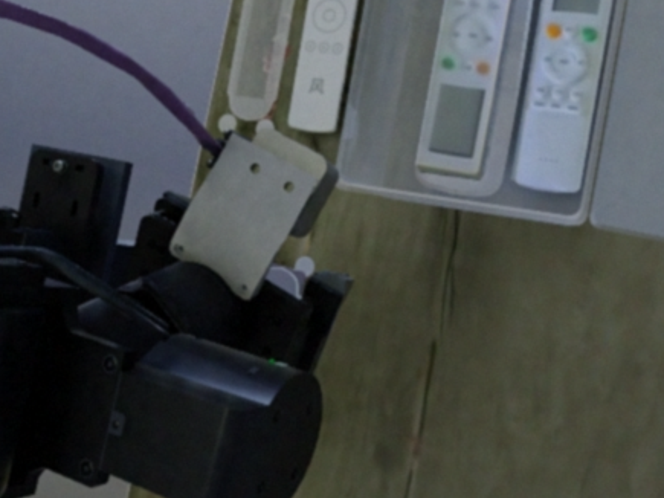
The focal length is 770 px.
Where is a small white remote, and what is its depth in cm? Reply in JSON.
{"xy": [325, 25], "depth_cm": 64.3}
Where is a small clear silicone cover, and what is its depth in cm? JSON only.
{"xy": [251, 57], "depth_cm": 67.6}
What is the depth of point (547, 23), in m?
0.58
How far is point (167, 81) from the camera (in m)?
1.54
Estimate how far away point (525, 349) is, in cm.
59.5
